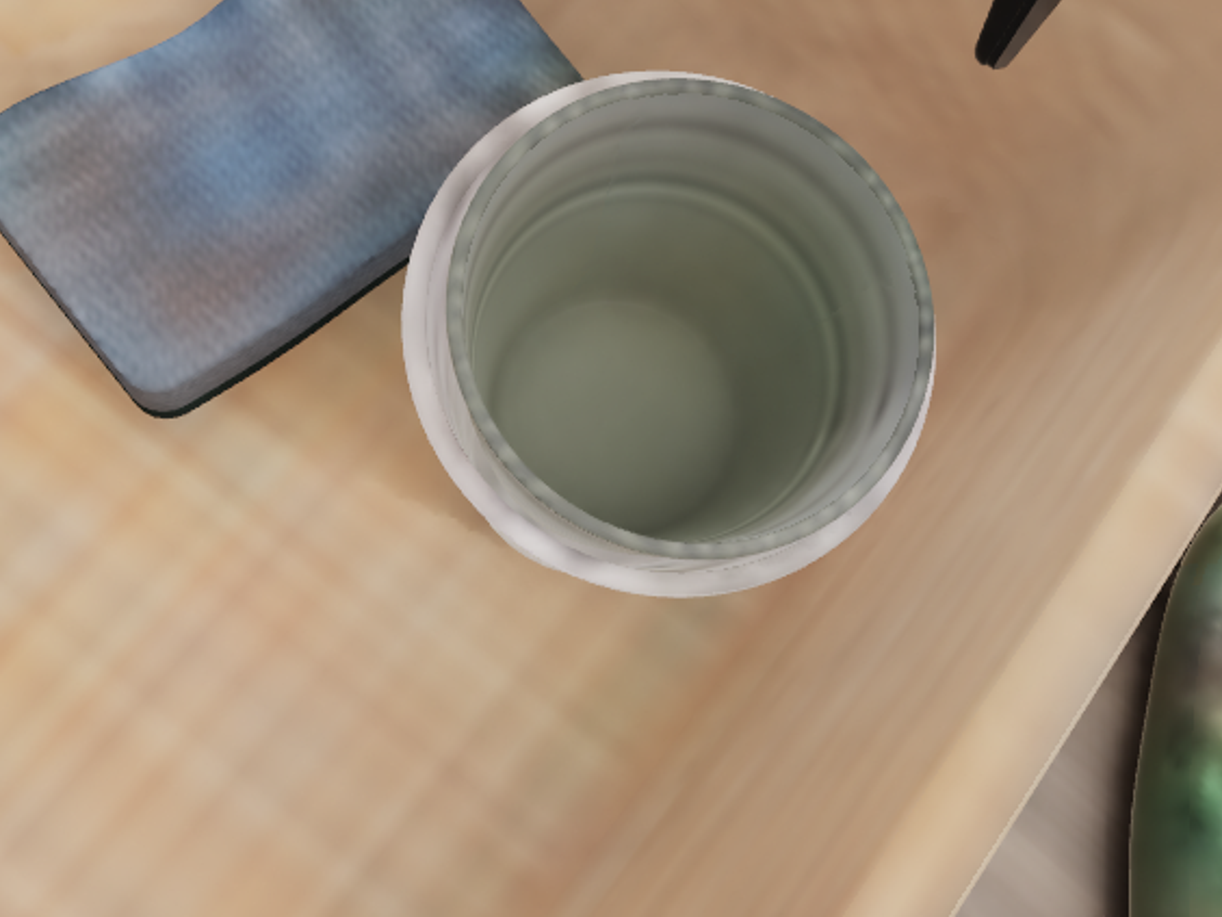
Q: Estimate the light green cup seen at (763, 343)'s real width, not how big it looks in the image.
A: 3.0 inches
